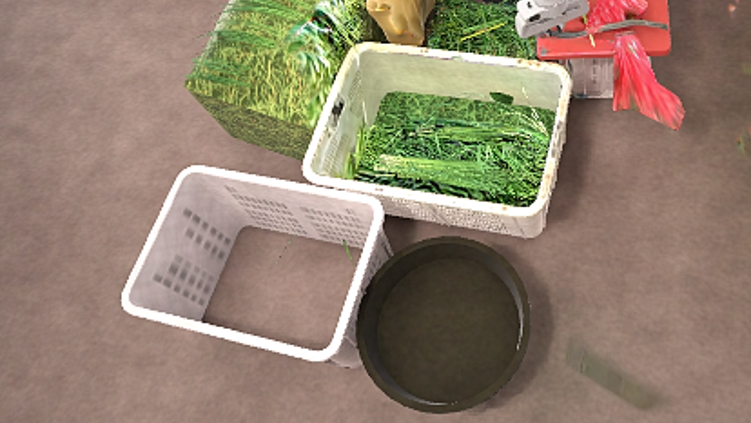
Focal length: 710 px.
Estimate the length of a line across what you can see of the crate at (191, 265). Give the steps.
True size ≈ 45.2 cm
Edge pixels: (240, 342), (281, 179)
Apparent size = √((281 - 240)² + (342 - 179)²) = 168 px
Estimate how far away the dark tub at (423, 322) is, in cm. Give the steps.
True size ≈ 45.7 cm
Edge pixels: (443, 236), (443, 413)
Apparent size = 413 - 236 = 177 px
Depth = focal length × true size / apparent size = 710 × 45.7 / 177 = 183.3 cm
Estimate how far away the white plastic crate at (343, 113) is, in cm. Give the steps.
True size ≈ 69.5 cm
Edge pixels: (320, 118), (560, 153)
Apparent size = √((560 - 320)² + (153 - 118)²) = 243 px
Depth = focal length × true size / apparent size = 710 × 69.5 / 243 = 203.1 cm
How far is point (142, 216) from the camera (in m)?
2.42
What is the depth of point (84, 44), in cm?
285.6
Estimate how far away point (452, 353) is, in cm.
185.8
